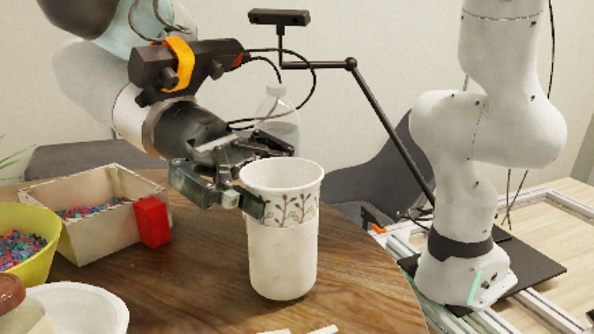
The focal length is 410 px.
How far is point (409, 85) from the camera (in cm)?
214.7
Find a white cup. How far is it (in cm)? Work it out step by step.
Position in the image: (279, 255)
Edges: (249, 256), (317, 252)
Size in the image = √((317 − 249)² + (256 − 252)²) = 68 px
Physical size ≈ 7.5 cm
Depth = focal length × physical size / size in the image = 410 × 7.5 / 68 = 45.2 cm
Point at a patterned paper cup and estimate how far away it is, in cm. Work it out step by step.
Position in the image: (294, 201)
Edges: (249, 191), (320, 191)
Size in the image = 320 − 249 = 71 px
Physical size ≈ 7.1 cm
Depth = focal length × physical size / size in the image = 410 × 7.1 / 71 = 41.0 cm
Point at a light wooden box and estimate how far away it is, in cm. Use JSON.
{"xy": [78, 250], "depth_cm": 49.7}
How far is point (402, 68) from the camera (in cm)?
208.4
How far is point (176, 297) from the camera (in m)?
0.471
